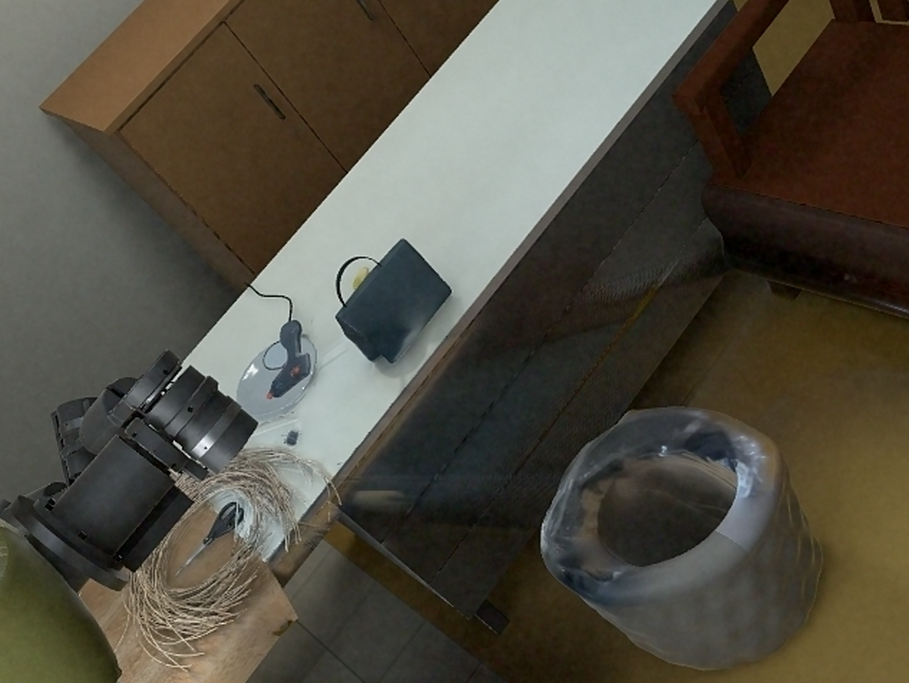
[request] Find the true width of the dark blue-grey box. [metres] A rough figure will do.
[reply] 0.2 metres.
[request] camera to the dark glue gun at pixel (281, 385) distance pls
[metres] A rough figure will do.
[reply] 2.1 metres.
